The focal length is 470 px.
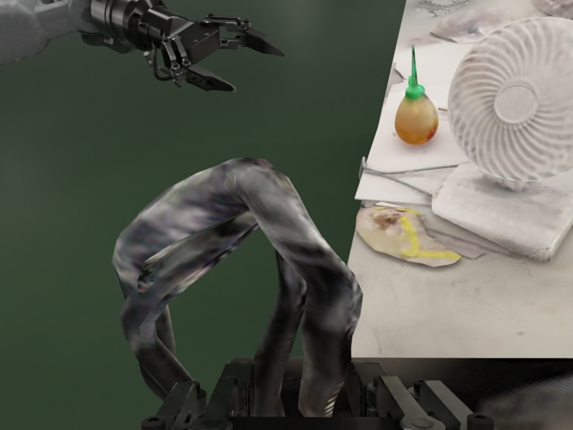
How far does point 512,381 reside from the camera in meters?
0.25

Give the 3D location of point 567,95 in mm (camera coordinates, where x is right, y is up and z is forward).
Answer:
(255, 108, 426)

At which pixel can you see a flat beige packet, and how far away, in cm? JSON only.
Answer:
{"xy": [386, 237], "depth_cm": 54.6}

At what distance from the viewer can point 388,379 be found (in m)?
0.15

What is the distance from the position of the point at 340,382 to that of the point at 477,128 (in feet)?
1.24

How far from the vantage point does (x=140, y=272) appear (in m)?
0.19

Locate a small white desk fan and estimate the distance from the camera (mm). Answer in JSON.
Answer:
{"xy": [489, 88], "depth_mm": 481}

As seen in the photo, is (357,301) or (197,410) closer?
(197,410)

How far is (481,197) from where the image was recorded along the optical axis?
1.749ft

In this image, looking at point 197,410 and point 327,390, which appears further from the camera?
point 327,390

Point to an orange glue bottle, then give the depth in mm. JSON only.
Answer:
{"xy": [411, 117], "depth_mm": 652}

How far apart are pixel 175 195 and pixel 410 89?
54.4 cm

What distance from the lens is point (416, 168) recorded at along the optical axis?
64.5 cm

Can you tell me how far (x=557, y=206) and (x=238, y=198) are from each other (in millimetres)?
451

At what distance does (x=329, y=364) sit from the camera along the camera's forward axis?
0.20m

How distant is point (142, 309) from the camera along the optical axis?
0.20 m

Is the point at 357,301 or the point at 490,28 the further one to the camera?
the point at 490,28

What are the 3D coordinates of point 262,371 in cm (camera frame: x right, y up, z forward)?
(-1.0, -6.7, 20.1)

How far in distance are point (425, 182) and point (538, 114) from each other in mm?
187

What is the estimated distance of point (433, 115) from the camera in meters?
0.65
